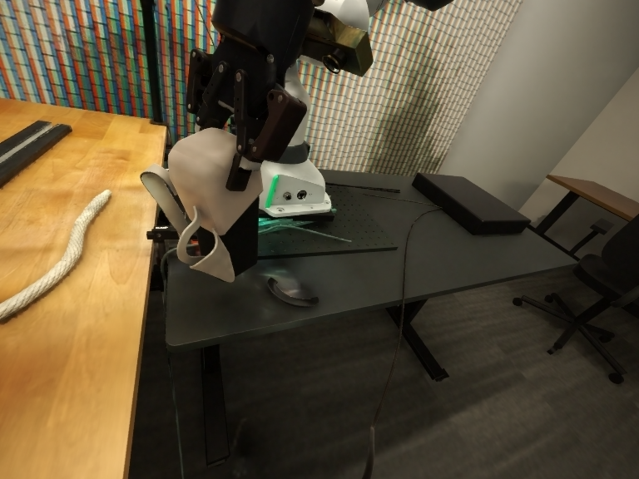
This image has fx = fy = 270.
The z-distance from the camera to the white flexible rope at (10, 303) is 335 mm.
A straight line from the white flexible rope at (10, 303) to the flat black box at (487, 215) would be 1068 mm long.
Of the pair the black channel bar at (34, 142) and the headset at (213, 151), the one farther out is the black channel bar.
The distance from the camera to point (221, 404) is 895 mm.
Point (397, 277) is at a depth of 583 mm.
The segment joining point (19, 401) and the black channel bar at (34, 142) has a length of 620 mm.
